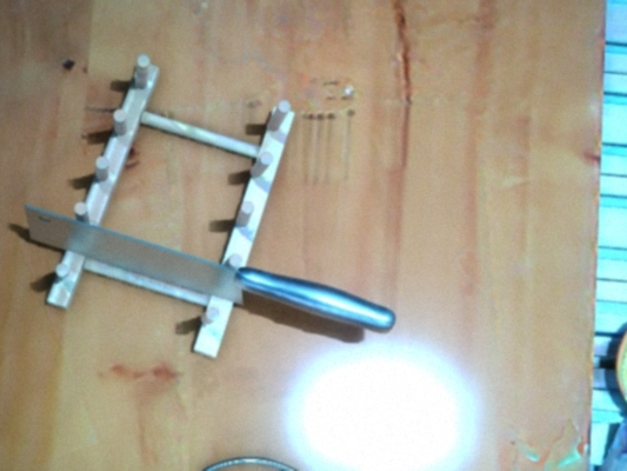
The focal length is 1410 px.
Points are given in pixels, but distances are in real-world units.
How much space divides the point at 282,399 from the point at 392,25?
1.080ft

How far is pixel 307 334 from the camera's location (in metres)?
1.145

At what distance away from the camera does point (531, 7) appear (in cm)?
120.8

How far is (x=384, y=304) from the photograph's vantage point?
1.155 m

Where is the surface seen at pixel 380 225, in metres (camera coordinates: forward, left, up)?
(1.165, -0.056, 0.008)

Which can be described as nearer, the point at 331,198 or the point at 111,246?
the point at 111,246

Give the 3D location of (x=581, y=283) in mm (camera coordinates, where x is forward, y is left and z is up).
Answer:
(1172, -223, -40)

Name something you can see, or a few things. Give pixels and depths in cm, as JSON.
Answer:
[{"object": "knife", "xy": [112, 241], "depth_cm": 106.5}, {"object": "wooden dish rack", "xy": [121, 146], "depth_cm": 113.8}]

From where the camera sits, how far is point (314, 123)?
117.5 cm

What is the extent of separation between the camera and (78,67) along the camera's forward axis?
116.4cm

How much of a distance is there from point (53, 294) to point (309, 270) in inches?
8.19

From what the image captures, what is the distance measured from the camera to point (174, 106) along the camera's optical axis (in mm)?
1166

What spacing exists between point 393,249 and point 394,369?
0.099 meters

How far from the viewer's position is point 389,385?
1144 mm

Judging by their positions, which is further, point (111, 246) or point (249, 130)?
point (249, 130)

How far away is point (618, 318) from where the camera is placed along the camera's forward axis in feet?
3.855

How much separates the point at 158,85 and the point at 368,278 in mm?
237
